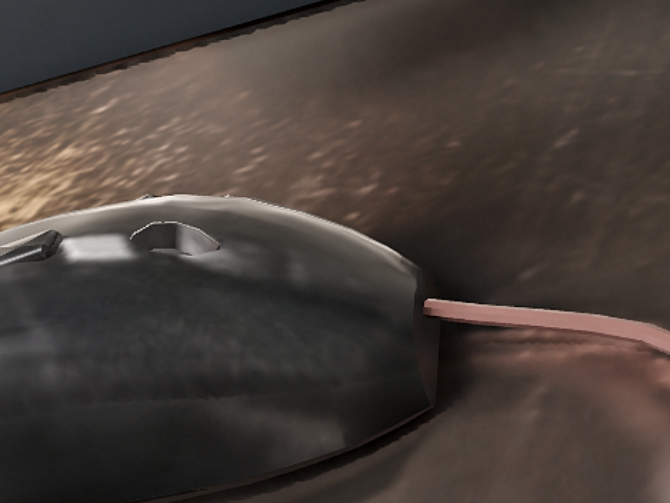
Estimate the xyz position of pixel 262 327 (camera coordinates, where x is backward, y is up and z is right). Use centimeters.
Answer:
(-26.8, -1.2, -1.2)

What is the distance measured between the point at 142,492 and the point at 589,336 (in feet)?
0.255

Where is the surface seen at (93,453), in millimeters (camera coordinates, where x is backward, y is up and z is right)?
(-266, -33, -39)

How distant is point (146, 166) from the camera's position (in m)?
0.418

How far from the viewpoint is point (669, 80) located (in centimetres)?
35.1

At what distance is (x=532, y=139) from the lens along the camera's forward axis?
350mm

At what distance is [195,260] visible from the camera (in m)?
0.278

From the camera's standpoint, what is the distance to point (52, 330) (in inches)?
10.56

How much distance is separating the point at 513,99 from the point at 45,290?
0.138 meters

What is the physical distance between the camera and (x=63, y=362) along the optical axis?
0.266 meters

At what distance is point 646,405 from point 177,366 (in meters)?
0.073

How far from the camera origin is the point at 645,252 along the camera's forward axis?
292mm

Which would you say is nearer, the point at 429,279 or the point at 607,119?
the point at 429,279

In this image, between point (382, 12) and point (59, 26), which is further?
point (59, 26)

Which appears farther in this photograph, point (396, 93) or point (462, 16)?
point (462, 16)

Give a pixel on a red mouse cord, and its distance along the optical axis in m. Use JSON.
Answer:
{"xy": [503, 313], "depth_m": 0.274}

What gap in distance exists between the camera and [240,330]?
267mm

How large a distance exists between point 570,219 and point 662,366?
5.9 centimetres
